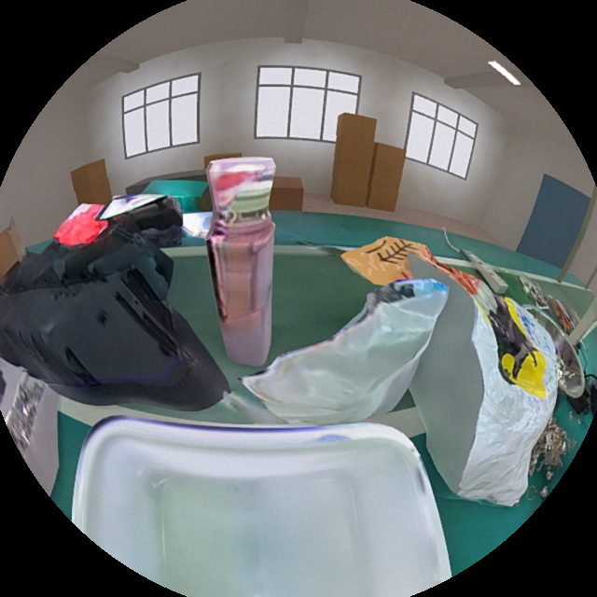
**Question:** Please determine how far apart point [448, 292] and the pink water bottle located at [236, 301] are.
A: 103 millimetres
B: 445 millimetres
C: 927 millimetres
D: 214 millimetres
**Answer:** D

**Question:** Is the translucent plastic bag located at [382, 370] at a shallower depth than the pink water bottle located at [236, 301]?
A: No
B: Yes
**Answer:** B

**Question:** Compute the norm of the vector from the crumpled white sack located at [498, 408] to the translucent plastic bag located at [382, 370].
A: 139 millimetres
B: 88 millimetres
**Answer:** A

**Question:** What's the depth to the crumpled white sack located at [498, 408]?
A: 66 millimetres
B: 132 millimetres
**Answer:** B

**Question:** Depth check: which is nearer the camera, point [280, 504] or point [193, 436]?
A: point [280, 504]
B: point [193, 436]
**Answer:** B

